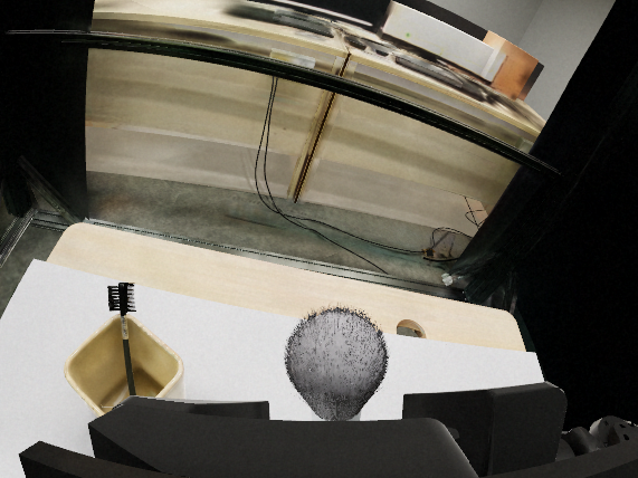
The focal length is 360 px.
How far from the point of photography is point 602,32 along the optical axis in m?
0.780

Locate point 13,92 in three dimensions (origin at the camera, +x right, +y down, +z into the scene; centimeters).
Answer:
(-121.9, -61.6, 99.6)

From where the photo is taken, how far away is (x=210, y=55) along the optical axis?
0.869m

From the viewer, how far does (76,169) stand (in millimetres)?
1120

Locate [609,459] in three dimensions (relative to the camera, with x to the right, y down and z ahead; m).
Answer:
(0.043, 0.032, 0.034)

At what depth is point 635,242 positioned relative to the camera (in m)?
1.065

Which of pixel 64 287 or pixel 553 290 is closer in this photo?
pixel 64 287

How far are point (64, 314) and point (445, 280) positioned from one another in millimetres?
1511

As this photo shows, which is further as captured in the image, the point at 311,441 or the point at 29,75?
the point at 29,75

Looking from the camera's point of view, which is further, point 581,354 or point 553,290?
point 553,290

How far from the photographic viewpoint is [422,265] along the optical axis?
169.3cm

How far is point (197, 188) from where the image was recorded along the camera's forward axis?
1.597 m

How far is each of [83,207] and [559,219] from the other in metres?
1.881

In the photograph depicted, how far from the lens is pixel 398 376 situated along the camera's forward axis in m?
0.427

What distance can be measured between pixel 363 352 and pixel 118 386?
1.058 ft

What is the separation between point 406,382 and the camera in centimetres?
42.4

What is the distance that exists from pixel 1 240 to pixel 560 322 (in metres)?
2.450
